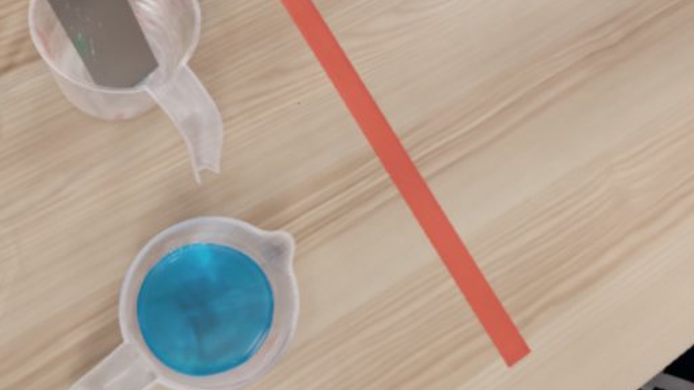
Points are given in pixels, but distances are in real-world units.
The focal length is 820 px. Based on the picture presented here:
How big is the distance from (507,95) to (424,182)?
0.10 m

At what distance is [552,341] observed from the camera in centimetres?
56.7

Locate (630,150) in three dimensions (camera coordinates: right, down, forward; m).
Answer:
(0.217, -0.034, 0.617)

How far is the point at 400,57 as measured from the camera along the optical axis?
59.5 centimetres

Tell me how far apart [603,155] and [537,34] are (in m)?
0.11

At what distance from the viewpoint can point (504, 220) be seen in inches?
22.90

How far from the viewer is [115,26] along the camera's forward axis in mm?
508

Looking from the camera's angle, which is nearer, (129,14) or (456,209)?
(129,14)

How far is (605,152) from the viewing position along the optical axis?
0.61 metres

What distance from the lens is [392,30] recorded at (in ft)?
1.97

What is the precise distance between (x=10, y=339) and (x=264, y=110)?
0.702 ft

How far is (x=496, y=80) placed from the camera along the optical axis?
60.7 cm

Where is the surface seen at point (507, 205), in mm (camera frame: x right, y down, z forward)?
(115, 7, 585)

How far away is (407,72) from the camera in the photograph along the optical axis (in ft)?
1.95

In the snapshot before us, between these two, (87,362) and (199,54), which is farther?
(199,54)

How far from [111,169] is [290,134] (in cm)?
12.0

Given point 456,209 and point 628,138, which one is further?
point 628,138
